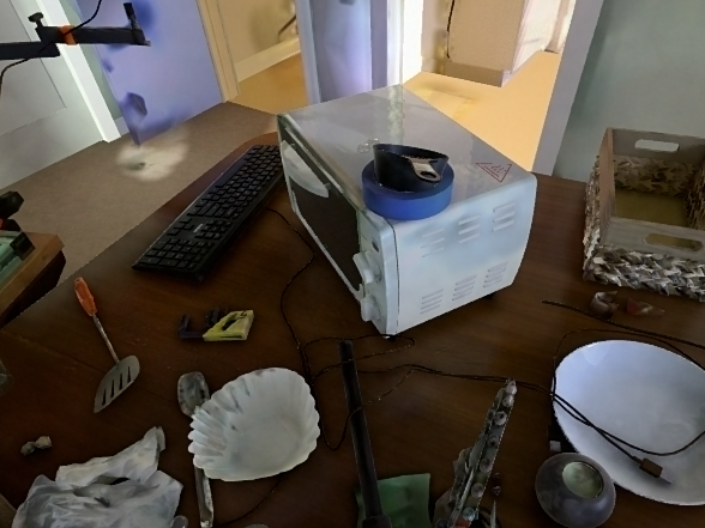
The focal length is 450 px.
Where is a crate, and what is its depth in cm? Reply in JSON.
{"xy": [704, 225], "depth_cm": 75.0}
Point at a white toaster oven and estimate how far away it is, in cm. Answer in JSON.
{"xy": [437, 259], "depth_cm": 56.2}
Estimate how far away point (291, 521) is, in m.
0.497
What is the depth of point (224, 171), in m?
0.971
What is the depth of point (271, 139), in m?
1.081
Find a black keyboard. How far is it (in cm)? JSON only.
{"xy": [222, 225], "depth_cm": 81.9}
